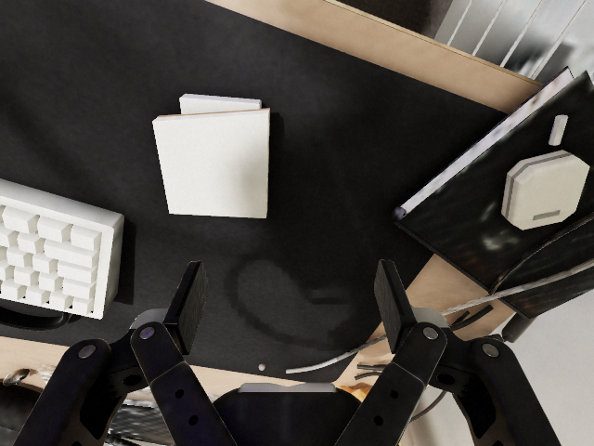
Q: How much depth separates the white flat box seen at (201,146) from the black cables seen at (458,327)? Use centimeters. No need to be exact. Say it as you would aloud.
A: fourteen centimetres
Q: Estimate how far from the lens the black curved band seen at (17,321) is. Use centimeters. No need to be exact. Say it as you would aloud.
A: thirty-three centimetres
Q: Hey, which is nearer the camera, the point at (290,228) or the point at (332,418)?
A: the point at (332,418)
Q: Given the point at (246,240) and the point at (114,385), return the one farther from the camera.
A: the point at (246,240)
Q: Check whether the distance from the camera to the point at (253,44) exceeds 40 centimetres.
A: no
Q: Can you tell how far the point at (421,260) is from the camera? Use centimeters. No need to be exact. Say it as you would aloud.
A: thirty centimetres
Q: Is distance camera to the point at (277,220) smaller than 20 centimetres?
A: no
